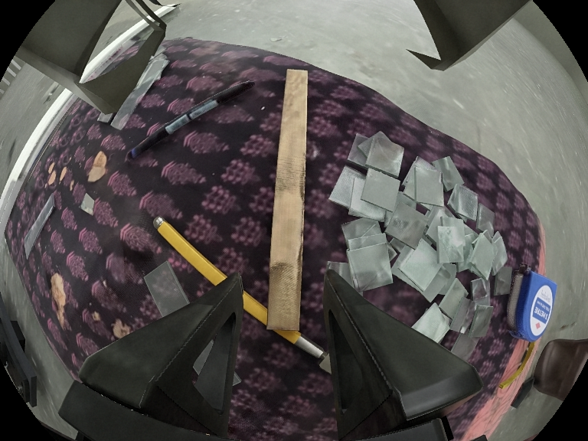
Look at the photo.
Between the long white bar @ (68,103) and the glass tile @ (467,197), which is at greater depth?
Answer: the long white bar
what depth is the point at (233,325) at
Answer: approx. 8.1cm
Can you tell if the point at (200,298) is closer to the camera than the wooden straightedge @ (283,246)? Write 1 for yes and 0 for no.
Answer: 1
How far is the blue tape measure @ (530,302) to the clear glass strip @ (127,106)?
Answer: approx. 46.8cm
